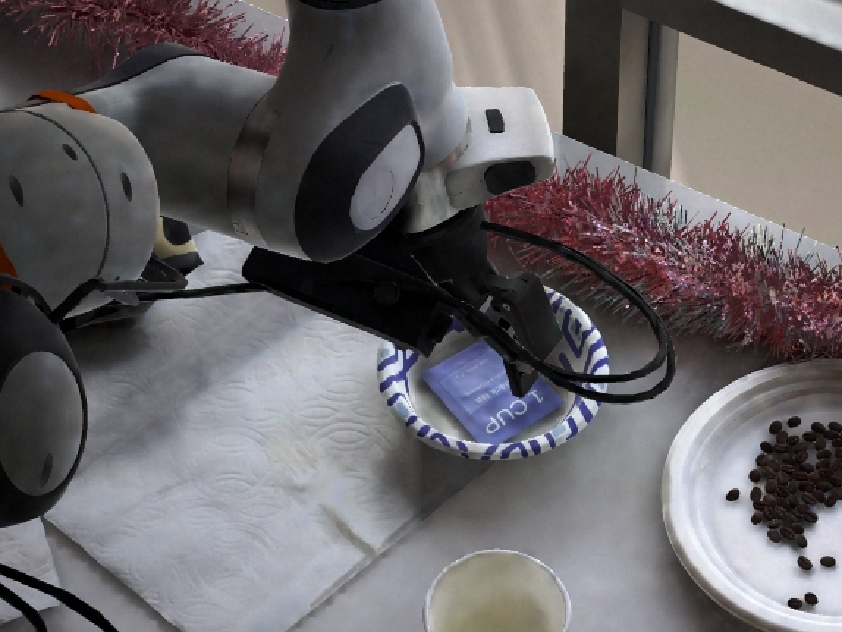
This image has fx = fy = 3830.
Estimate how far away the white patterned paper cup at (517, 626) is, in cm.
225.6
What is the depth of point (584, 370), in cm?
248.8
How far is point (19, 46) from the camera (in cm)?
268.6
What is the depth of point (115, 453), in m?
2.47
